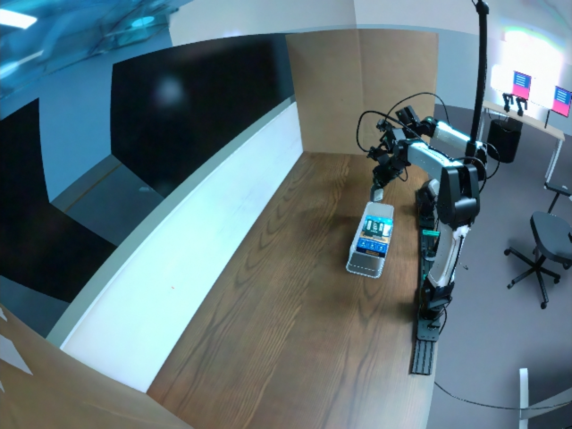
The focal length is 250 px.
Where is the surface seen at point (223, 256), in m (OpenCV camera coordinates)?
(-0.247, 0.169, 0.962)

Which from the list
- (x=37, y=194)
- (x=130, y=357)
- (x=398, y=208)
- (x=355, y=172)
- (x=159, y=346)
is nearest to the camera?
(x=37, y=194)

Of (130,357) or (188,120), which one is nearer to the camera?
(130,357)

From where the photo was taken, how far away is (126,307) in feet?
1.780

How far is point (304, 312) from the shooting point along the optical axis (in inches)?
30.26

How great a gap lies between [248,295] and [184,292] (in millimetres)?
228

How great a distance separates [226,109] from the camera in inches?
36.51

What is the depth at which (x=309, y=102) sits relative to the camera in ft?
4.713

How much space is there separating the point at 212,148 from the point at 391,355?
3.030ft

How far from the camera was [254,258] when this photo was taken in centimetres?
98.6

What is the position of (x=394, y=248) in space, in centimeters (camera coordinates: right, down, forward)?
(42.7, 13.2, 91.3)

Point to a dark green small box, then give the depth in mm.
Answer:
(371, 230), 794 mm

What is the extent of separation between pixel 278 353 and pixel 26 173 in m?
0.797

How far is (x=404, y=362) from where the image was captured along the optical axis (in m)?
0.573

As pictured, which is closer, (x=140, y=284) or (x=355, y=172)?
(x=140, y=284)

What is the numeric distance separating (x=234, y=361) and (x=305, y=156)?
4.249 feet

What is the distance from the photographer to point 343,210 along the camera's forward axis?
44.70 inches

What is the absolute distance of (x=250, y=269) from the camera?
94.4 centimetres
